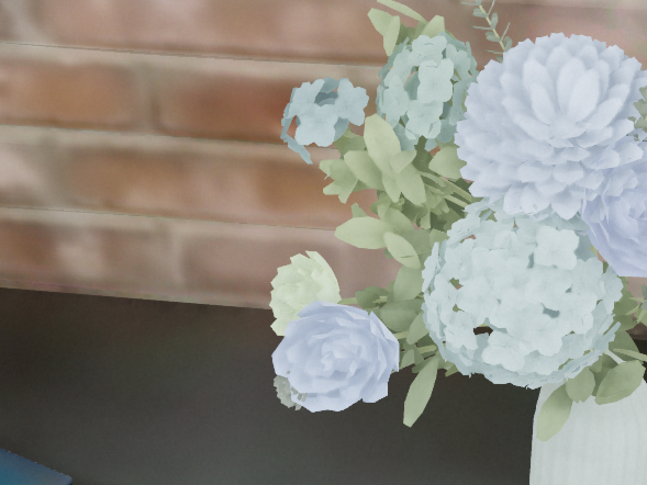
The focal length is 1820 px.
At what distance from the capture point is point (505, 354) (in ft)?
2.55

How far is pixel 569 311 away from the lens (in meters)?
0.77

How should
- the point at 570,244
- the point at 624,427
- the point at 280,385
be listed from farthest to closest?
the point at 624,427 → the point at 280,385 → the point at 570,244

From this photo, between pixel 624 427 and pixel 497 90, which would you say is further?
pixel 624 427

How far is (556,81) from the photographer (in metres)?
0.80

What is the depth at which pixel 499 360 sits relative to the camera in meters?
0.78

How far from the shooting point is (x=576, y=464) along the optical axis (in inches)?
37.00

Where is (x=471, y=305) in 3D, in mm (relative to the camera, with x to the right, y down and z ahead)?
(64, 27, 783)

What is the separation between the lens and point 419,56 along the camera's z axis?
82.7cm

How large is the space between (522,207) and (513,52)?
2.74 inches

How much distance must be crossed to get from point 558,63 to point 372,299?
0.469 feet

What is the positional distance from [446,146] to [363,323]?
0.09 m

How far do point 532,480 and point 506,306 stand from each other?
9.24 inches

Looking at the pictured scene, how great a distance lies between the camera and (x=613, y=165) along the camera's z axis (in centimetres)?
77.6

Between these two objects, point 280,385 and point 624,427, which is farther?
point 624,427

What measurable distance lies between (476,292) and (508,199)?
4.7 centimetres

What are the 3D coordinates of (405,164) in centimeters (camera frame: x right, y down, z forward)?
(3.6, -3.5, 80.3)

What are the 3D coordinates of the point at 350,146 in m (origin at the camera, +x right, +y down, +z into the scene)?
(0.013, -0.045, 0.845)

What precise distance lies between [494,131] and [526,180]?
26 mm

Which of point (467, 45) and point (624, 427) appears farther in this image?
point (624, 427)

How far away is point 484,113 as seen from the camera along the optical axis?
0.79m

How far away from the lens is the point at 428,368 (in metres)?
0.83

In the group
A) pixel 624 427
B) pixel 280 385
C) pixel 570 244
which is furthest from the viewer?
pixel 624 427
